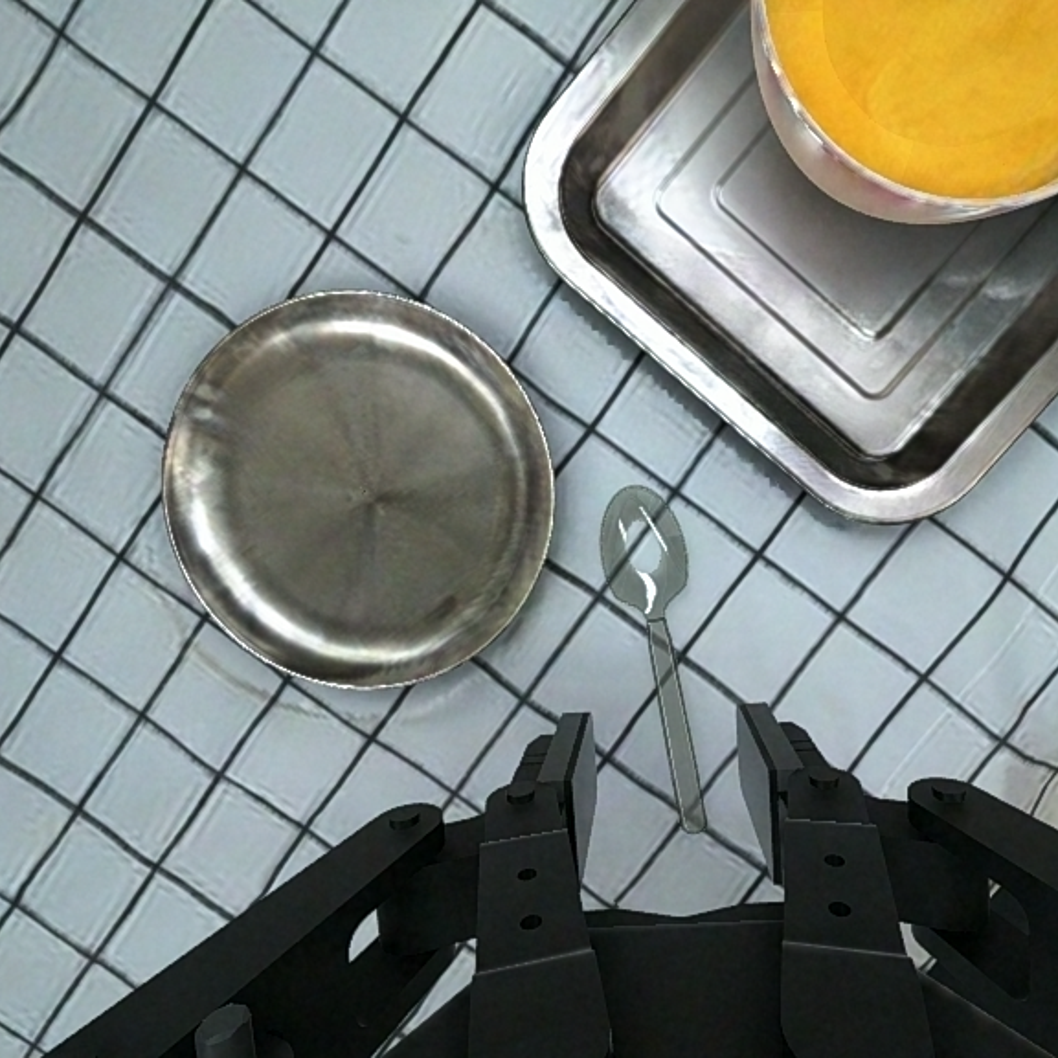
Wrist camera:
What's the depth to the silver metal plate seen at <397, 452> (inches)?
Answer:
9.2 inches
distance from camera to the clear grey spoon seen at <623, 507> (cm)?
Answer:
23.4 centimeters
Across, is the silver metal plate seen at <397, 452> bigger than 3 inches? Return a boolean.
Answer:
True
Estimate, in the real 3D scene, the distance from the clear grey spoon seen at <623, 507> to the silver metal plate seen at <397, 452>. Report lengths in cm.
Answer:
8.4 centimeters
